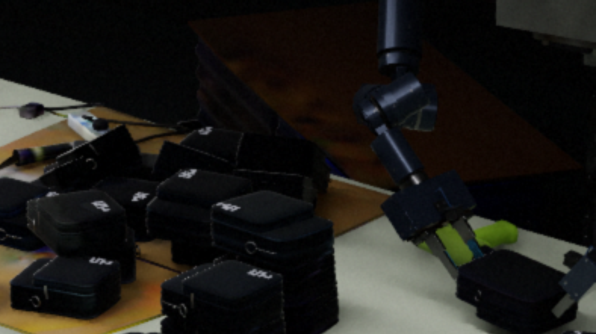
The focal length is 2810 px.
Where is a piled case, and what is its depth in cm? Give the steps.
Position in the image: (90, 156)
Edges: (79, 145), (96, 180)
Size in the image = sqrt((96 - 79)**2 + (180 - 145)**2) = 39 px
Physical size ~ 7.2 cm
Distance = focal length * physical size / size in the image = 2810 * 7.2 / 39 = 518.8 cm
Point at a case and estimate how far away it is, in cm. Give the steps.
Position in the image: (217, 292)
Edges: (160, 298), (282, 298)
Size in the image = 282 - 160 = 122 px
Physical size ~ 20.0 cm
Distance = focal length * physical size / size in the image = 2810 * 20.0 / 122 = 460.7 cm
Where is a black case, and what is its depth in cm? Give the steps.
Position in the image: (505, 277)
Edges: (458, 268), (575, 318)
Size in the image = sqrt((575 - 458)**2 + (318 - 268)**2) = 127 px
Physical size ~ 21.0 cm
Distance = focal length * physical size / size in the image = 2810 * 21.0 / 127 = 464.6 cm
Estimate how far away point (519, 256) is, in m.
4.727
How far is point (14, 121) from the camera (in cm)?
565.4
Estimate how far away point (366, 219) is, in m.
5.129
